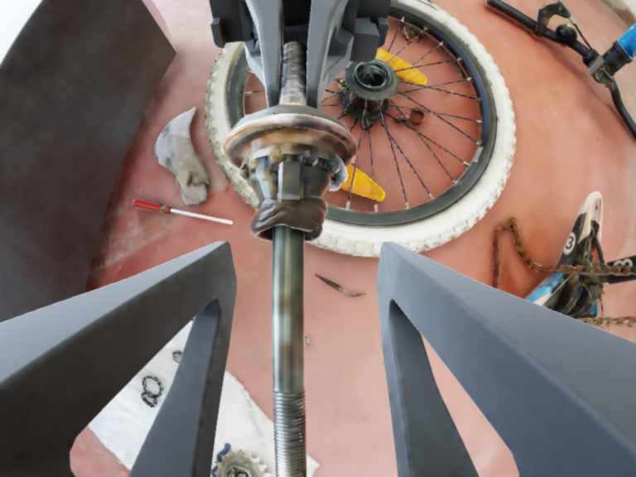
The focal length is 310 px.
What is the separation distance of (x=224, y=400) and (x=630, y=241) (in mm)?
685

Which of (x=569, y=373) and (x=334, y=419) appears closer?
(x=569, y=373)

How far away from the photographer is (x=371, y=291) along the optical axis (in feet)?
1.10

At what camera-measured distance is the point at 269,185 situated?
8.1cm

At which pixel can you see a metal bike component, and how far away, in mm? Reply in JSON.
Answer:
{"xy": [281, 281], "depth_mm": 81}

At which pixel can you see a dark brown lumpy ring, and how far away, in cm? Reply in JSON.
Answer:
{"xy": [311, 224], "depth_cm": 8.2}

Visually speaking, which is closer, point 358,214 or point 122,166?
point 358,214

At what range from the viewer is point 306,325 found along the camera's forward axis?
334 mm

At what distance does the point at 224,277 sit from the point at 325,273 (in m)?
0.27

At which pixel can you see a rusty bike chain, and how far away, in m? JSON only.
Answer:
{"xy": [561, 268], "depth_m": 0.271}

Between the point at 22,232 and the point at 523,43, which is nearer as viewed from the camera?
the point at 22,232

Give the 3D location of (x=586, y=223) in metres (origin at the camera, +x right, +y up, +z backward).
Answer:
(0.333, 0.019, -0.278)

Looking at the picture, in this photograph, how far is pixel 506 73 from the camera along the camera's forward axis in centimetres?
36.1

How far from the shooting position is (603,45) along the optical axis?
372 mm

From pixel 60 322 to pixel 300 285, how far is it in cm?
6.3

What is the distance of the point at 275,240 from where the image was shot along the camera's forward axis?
0.276 ft

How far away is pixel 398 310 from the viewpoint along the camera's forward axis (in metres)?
0.06

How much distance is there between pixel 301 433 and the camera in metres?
0.07

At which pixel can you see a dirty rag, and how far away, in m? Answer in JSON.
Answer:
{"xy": [173, 147], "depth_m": 0.321}

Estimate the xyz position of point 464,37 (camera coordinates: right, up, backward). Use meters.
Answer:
(0.193, 0.266, -0.313)

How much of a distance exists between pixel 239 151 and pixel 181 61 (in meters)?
0.40
